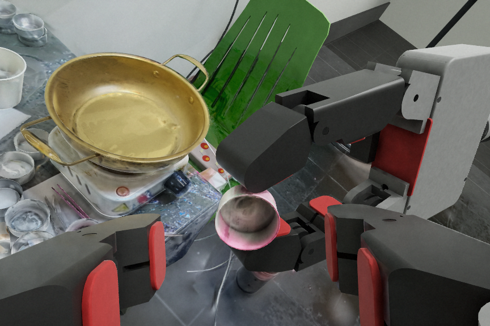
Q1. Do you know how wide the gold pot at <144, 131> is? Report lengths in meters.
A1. 0.189 m

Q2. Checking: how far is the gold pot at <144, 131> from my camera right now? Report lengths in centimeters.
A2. 44.8 cm

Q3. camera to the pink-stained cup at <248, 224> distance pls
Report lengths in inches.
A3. 8.9 in

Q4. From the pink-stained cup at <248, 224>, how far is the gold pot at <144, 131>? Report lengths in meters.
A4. 0.280 m

